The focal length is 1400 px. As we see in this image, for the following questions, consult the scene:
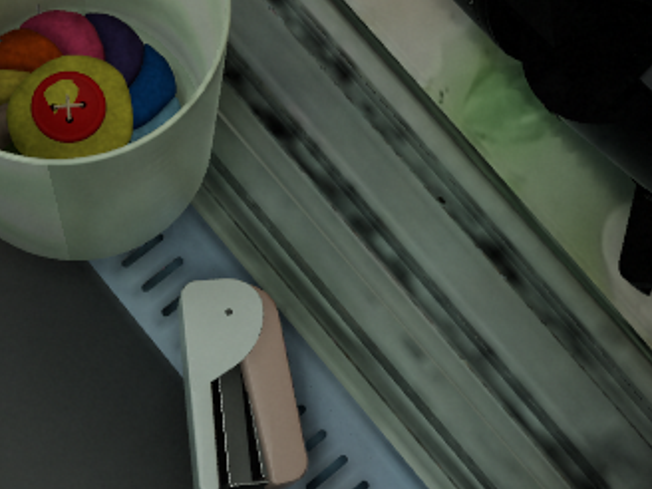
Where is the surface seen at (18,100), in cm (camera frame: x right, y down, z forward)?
(-10.2, -4.8, 46.3)

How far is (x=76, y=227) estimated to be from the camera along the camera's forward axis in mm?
427

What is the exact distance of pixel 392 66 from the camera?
1.673ft

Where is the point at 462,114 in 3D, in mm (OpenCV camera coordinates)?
(48, -46, 499)

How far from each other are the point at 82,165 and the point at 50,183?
1.8 cm

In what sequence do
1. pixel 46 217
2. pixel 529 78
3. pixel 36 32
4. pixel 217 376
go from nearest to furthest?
1. pixel 529 78
2. pixel 46 217
3. pixel 217 376
4. pixel 36 32

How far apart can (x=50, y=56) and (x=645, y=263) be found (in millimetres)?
207

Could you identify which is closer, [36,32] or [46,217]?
[46,217]

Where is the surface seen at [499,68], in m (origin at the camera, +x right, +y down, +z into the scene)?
(0.062, -0.063, 0.503)

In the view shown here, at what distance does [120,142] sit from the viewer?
466mm

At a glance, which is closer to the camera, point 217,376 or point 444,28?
point 217,376

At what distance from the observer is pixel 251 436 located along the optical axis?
0.45m

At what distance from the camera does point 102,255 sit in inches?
18.31

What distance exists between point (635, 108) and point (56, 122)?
217 millimetres

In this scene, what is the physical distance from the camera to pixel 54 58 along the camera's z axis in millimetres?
472

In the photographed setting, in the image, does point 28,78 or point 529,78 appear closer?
point 529,78

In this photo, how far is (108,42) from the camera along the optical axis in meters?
0.48

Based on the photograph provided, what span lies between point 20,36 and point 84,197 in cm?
10.2

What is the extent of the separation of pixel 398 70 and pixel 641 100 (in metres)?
0.20

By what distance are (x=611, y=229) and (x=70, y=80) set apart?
0.19 meters

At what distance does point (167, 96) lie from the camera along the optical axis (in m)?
0.48

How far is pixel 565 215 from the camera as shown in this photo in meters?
0.49

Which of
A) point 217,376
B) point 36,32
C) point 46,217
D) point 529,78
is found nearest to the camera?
point 529,78
